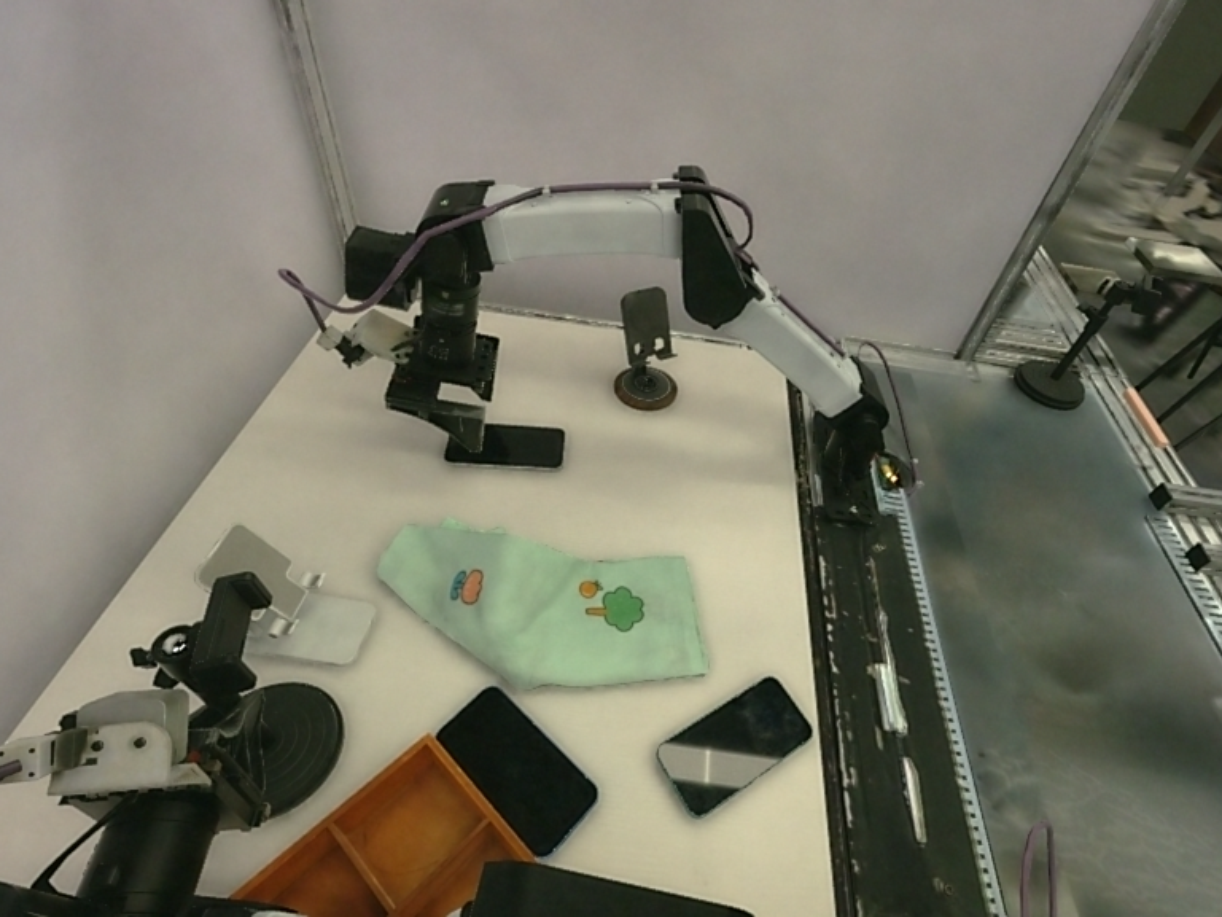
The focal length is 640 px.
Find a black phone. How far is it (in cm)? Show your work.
Location: (731, 766)
Opposite edges: (672, 787), (794, 702)
Apparent size = √((794 − 672)² + (787 − 702)²) = 149 px
Physical size ≈ 14.7 cm
Depth = focal length × physical size ÷ apparent size = 640 × 14.7 ÷ 149 = 63.1 cm
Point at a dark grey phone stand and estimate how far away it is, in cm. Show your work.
Location: (637, 390)
Opposite edges: (645, 288), (645, 410)
Apparent size = 410 − 288 = 122 px
Physical size ≈ 16.7 cm
Depth = focal length × physical size ÷ apparent size = 640 × 16.7 ÷ 122 = 87.6 cm
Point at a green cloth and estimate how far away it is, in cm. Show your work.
Location: (497, 607)
Opposite edges: (388, 587), (702, 640)
Apparent size = √((702 − 388)² + (640 − 587)²) = 318 px
Physical size ≈ 33.0 cm
Depth = focal length × physical size ÷ apparent size = 640 × 33.0 ÷ 318 = 66.4 cm
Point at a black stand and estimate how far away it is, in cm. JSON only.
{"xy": [1033, 379], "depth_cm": 105.2}
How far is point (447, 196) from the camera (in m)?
0.586
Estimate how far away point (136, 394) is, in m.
0.657
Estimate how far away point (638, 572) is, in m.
0.713
